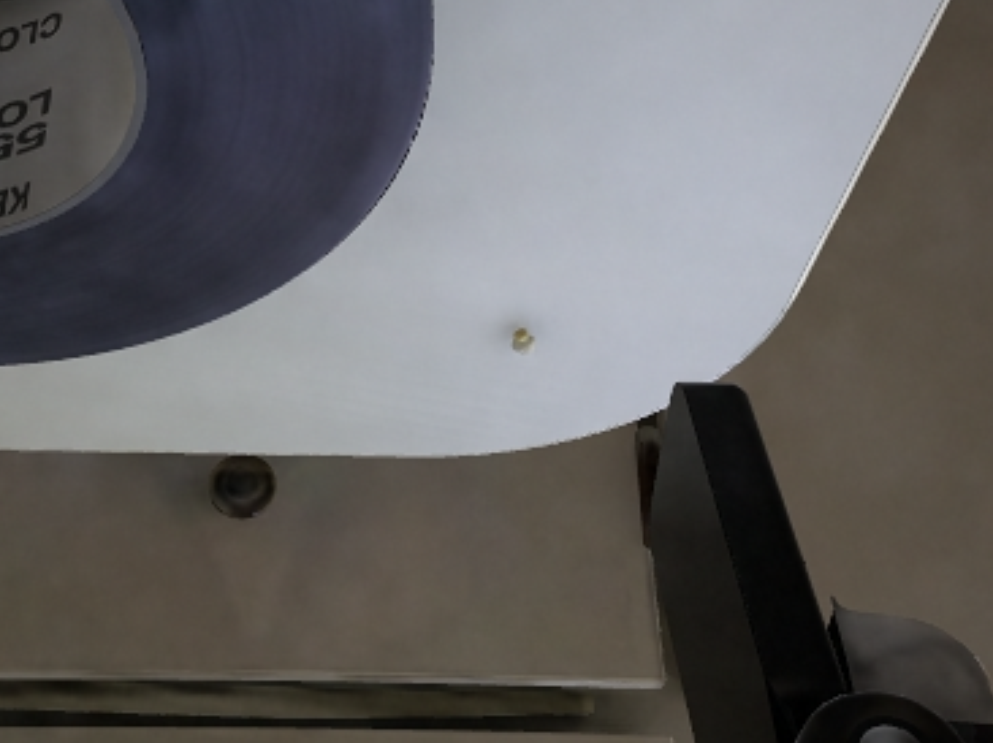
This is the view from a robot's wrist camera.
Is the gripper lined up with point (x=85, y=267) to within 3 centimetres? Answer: no
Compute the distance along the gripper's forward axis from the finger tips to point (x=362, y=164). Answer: about 6.2 centimetres
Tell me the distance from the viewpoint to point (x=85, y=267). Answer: about 23.1 centimetres
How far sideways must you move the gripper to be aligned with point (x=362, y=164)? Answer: right by 0.5 centimetres
